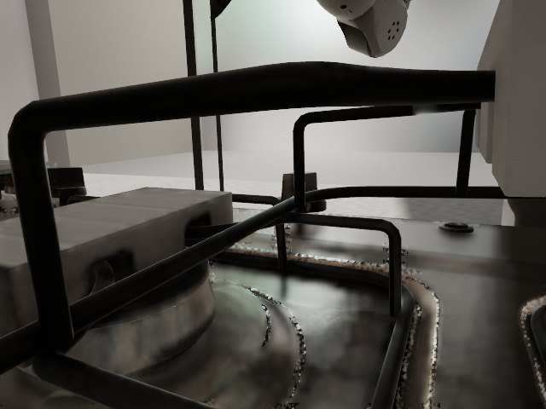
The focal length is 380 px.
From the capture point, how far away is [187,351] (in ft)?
0.396

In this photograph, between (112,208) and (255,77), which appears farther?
(112,208)

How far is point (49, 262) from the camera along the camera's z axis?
60 mm

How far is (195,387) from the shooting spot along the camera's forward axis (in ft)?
0.342

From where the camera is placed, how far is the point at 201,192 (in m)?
0.162

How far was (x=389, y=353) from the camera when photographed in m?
0.120

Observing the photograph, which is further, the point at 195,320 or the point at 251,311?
the point at 251,311

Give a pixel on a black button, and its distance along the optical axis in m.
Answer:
[450,227], 0.254 m

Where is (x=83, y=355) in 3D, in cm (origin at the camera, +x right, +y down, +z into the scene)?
(-5.1, 4.0, 10.2)

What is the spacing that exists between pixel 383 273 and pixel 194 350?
10.2cm

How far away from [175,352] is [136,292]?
40mm

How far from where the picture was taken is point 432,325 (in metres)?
0.137

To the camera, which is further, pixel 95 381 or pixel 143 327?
pixel 143 327

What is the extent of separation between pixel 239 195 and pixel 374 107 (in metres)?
0.090

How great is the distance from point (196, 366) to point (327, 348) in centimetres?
4.6

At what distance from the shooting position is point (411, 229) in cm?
26.5

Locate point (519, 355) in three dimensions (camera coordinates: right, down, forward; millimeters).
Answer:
(75, 46, 116)

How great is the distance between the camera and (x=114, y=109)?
4.5cm
